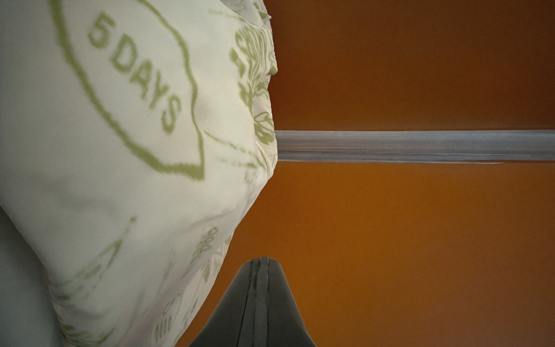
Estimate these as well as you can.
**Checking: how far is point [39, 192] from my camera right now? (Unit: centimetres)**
5.8 centimetres.

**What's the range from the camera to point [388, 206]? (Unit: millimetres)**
502 millimetres.

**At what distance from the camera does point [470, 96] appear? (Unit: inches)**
19.8 inches.

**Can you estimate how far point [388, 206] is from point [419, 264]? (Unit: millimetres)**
99 millimetres.

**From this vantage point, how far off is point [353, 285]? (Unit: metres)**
0.419 metres.

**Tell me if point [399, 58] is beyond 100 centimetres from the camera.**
No.

